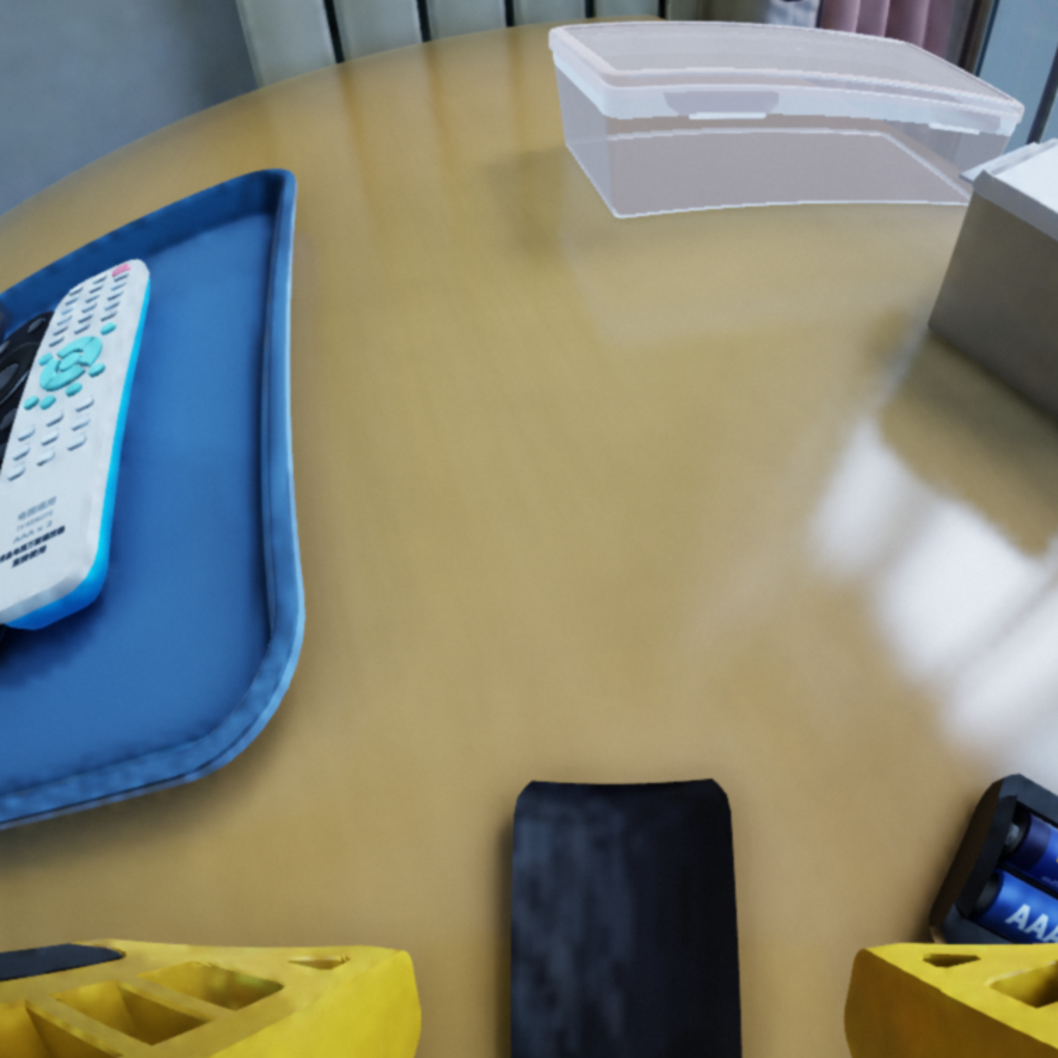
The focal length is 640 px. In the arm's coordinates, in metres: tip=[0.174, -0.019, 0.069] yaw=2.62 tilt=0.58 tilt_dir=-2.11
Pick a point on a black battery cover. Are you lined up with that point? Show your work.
Black battery cover: pixel (663, 929)
Spot straight below the gripper: (624, 975)
Offset right in the image ≈ 0.006 m
Offset up in the image ≈ 0.007 m
Image right, in the arm's axes = (cos(yaw), sin(yaw)) = (cos(2.62), sin(2.62)) = (-0.867, 0.498)
Image up, in the arm's axes = (-sin(yaw), cos(yaw)) = (-0.498, -0.867)
Move = offset right · image right + offset up · image up = 0.006 · (-0.867, 0.498) + 0.007 · (-0.498, -0.867) = (-0.009, -0.003) m
Goal = tip + move = (0.174, -0.019) + (-0.009, -0.003) = (0.165, -0.022) m
Length of the move = √((-0.009)² + (-0.003)²) = 0.009 m
Lined up (within 0.02 m)? 0.009 < 0.02, so yes
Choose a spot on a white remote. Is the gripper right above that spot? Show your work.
White remote: pixel (61, 472)
Spot straight below the gripper: (624, 975)
Offset right in the image ≈ -0.145 m
Offset up in the image ≈ 0.091 m
Image right, in the arm's axes = (cos(yaw), sin(yaw)) = (cos(2.62), sin(2.62)) = (-0.867, 0.498)
Image up, in the arm's axes = (-sin(yaw), cos(yaw)) = (-0.498, -0.867)
Move = offset right · image right + offset up · image up = -0.145 · (-0.867, 0.498) + 0.091 · (-0.498, -0.867) = (0.080, -0.151) m
Goal = tip + move = (0.174, -0.019) + (0.080, -0.151) = (0.254, -0.170) m
Length of the move = √(0.080² + (-0.151)²) = 0.171 m
Lined up (within 0.02 m)? 0.171 ≥ 0.02, so no
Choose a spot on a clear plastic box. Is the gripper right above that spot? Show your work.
Clear plastic box: pixel (866, 100)
Spot straight below the gripper: (624, 975)
Offset right in the image ≈ 0.086 m
Offset up in the image ≈ 0.246 m
Image right, in the arm's axes = (cos(yaw), sin(yaw)) = (cos(2.62), sin(2.62)) = (-0.867, 0.498)
Image up, in the arm's axes = (-sin(yaw), cos(yaw)) = (-0.498, -0.867)
Move = offset right · image right + offset up · image up = 0.086 · (-0.867, 0.498) + 0.246 · (-0.498, -0.867) = (-0.197, -0.170) m
Goal = tip + move = (0.174, -0.019) + (-0.197, -0.170) = (-0.023, -0.189) m
Length of the move = √((-0.197)² + (-0.170)²) = 0.260 m
Lined up (within 0.02 m)? 0.260 ≥ 0.02, so no
